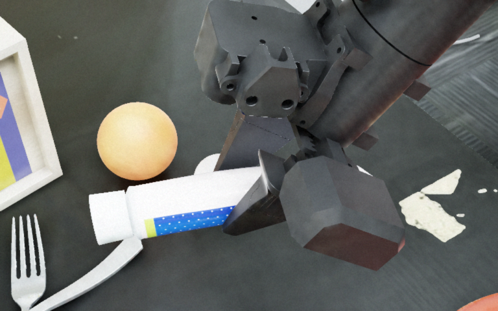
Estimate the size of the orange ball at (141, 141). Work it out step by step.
Physical size: about 6.1 cm
Opposite edges: (97, 141), (177, 141)
Size in the image = 177 - 97 = 80 px
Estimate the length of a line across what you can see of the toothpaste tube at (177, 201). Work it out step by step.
Physical size: about 3.2 cm
Opposite edges: (173, 178), (182, 231)
Size in the image = sqrt((182 - 173)^2 + (231 - 178)^2) = 54 px
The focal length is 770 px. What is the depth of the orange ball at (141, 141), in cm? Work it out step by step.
Distance = focal length * physical size / size in the image = 770 * 6.1 / 80 = 58.7 cm
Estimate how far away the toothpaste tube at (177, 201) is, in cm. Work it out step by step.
Distance = focal length * physical size / size in the image = 770 * 3.2 / 54 = 45.6 cm
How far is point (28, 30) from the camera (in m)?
0.758
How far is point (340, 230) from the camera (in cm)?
36.1
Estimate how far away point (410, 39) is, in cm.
37.4
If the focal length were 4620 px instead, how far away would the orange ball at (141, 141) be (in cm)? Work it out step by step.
Distance = focal length * physical size / size in the image = 4620 * 6.1 / 80 = 352.3 cm
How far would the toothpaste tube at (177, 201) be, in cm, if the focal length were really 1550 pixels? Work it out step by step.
Distance = focal length * physical size / size in the image = 1550 * 3.2 / 54 = 91.9 cm
